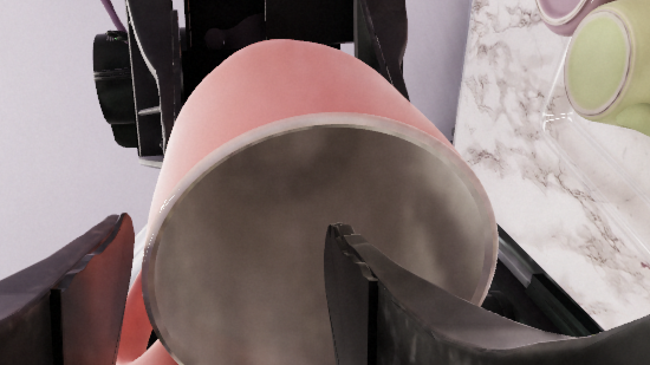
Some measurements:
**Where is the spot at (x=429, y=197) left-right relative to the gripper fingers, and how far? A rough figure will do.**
Right 6 centimeters.

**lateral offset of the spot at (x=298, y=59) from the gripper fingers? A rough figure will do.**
Right 2 centimeters.

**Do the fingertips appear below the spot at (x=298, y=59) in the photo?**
Yes.

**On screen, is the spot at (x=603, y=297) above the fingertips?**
No.

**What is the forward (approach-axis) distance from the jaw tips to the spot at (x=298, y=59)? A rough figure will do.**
3 centimeters.

